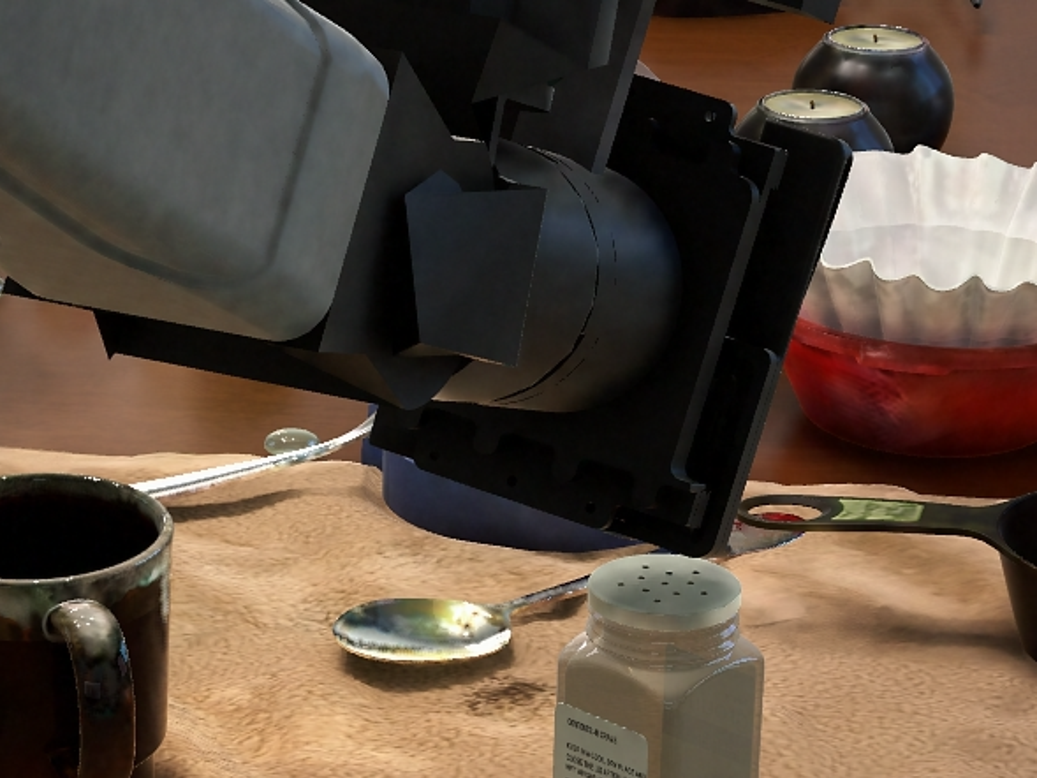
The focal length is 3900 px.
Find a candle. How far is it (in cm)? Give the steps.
Position in the image: (823, 104)
Edge pixels: (762, 105), (864, 105)
Span in the image = 864 - 762 = 102 px
True span: about 4.2 cm
Depth = focal length * true span / span in the image = 3900 * 4.2 / 102 = 160.6 cm
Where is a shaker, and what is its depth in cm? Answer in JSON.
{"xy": [666, 717], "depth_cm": 96.8}
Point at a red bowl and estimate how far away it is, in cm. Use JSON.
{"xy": [942, 391], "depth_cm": 132.7}
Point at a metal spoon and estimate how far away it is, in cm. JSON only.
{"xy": [433, 631], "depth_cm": 119.9}
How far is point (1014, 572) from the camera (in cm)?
117.0
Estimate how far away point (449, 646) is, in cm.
119.2
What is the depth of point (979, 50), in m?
1.841
